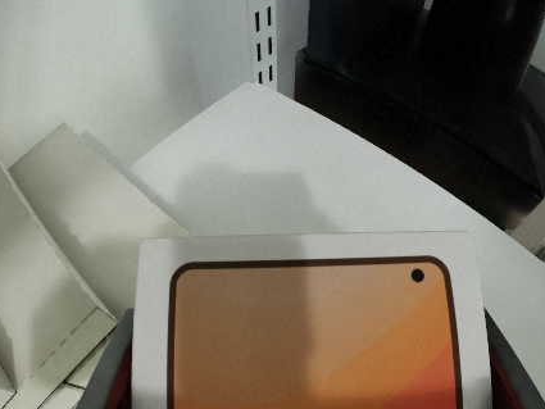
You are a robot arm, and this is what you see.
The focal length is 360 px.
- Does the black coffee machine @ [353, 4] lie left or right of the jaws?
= right
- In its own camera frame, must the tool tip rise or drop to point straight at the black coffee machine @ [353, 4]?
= up
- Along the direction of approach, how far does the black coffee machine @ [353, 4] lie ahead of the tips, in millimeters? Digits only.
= 349
